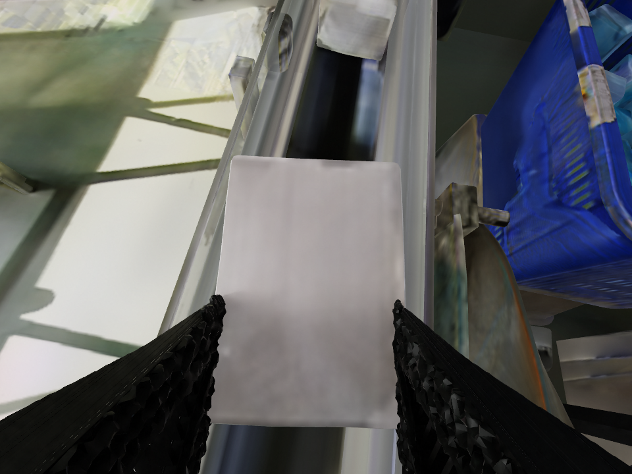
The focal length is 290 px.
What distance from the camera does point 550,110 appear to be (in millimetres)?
593

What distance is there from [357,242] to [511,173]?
0.78m

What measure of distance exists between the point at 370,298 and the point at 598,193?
1.810 feet

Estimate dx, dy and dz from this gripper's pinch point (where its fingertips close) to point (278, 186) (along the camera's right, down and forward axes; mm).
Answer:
(-11, -43, 1)

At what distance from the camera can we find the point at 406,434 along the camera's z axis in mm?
76

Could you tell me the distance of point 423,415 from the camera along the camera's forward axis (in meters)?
0.07

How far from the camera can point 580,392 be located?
0.95m

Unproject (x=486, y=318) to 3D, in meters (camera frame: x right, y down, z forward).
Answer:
(0.144, 0.068, 0.244)

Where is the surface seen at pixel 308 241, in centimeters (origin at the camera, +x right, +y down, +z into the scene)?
(-0.2, 0.1, 9.6)

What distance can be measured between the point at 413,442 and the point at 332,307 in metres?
0.04

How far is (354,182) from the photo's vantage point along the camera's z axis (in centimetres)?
10.1

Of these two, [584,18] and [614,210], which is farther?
[584,18]

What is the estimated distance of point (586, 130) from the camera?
1.604ft

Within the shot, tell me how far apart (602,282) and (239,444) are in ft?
2.35

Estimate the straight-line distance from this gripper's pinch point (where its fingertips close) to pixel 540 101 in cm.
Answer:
79.9

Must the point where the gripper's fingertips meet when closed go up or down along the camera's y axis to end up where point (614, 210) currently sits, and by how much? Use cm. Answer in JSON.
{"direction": "up", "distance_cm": 6.3}

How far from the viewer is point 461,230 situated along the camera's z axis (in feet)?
0.62

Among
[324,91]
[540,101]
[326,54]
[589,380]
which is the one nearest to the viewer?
[324,91]

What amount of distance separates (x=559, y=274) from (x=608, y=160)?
25.3 centimetres

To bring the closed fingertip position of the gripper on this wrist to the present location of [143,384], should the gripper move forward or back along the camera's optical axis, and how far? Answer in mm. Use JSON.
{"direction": "back", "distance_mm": 47}

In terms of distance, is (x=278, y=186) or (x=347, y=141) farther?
(x=347, y=141)

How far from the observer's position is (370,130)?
341 mm

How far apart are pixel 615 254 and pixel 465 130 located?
2.315 feet

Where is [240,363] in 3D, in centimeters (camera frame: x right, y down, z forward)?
(-2.2, 3.7, 8.6)

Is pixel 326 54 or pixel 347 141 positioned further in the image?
pixel 326 54

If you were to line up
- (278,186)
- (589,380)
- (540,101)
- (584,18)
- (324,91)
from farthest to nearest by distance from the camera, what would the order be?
1. (589,380)
2. (540,101)
3. (584,18)
4. (324,91)
5. (278,186)

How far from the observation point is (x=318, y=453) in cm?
21.9
